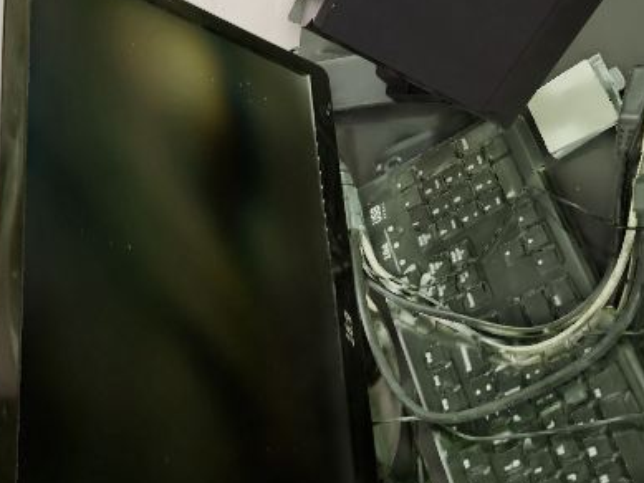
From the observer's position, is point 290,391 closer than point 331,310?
Yes

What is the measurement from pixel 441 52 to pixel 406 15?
0.67 inches

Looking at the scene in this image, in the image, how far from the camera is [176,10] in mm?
718

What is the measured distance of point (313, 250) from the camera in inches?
28.70

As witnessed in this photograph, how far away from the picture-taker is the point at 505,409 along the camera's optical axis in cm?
66.5

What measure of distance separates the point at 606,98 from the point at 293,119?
24.1cm

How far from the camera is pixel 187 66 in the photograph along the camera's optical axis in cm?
70.8

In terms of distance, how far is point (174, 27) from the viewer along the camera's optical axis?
2.344ft

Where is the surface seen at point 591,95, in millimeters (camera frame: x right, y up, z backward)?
(198, 107, -706)

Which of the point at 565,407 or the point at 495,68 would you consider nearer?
the point at 495,68

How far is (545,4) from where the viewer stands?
0.30 m

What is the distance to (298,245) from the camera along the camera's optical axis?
28.30 inches

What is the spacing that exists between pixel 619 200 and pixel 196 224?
0.29 m

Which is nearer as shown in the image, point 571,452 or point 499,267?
point 571,452

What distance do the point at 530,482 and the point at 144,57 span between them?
38.9 cm

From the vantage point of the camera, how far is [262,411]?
630 mm

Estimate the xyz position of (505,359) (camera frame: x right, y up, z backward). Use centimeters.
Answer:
(12.8, -8.2, -67.5)

